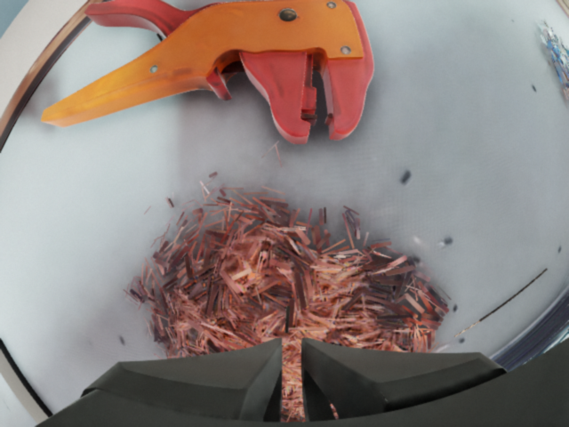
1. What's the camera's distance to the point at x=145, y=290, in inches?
Somewhere near 4.4 in.
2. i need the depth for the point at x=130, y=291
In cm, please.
The camera is 11.2 cm from the point at x=130, y=291.
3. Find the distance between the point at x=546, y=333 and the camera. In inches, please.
Around 4.2 in.
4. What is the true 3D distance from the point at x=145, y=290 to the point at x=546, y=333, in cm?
Just about 27.7 cm.
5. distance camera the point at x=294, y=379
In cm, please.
The depth is 10.1 cm.
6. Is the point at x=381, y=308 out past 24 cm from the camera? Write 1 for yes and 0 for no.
0
